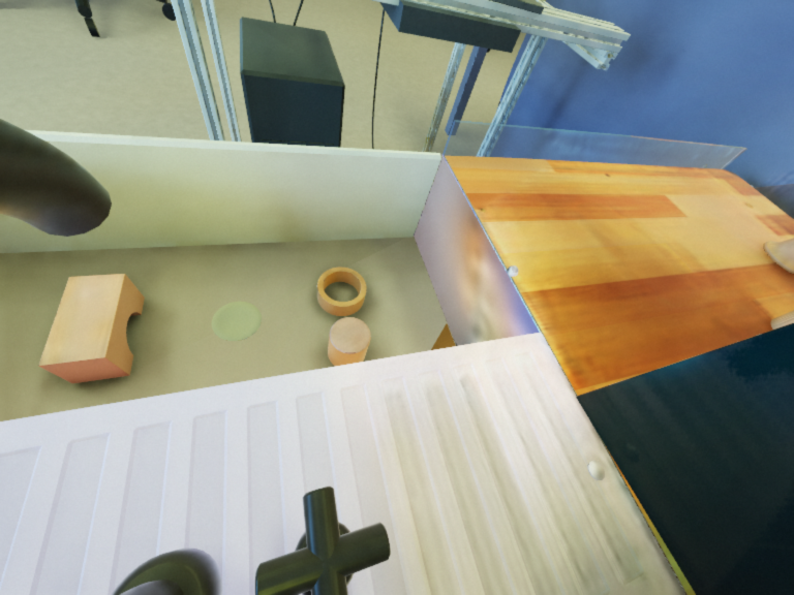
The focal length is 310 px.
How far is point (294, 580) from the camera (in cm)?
7.7
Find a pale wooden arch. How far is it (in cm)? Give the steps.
Position in the image: (89, 350)
Endpoints: (82, 382), (102, 274)
Apparent span = sqrt((102 - 82)^2 + (382 - 274)^2) = 110 px
Actual span ≈ 6.7 cm
Depth = focal length * actual span / apparent span = 310 * 6.7 / 110 = 18.9 cm
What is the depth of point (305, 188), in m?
0.244
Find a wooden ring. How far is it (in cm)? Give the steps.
Position in the image: (360, 285)
Endpoints: (317, 291), (365, 291)
Apparent span = 365 - 317 = 48 px
Actual span ≈ 3.8 cm
Depth = focal length * actual span / apparent span = 310 * 3.8 / 48 = 24.5 cm
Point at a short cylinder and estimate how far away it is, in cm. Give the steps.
Position in the image: (345, 335)
Endpoints: (328, 341), (369, 341)
Apparent span = 369 - 328 = 41 px
Actual span ≈ 2.8 cm
Depth = focal length * actual span / apparent span = 310 * 2.8 / 41 = 21.2 cm
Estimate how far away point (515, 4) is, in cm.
33.3
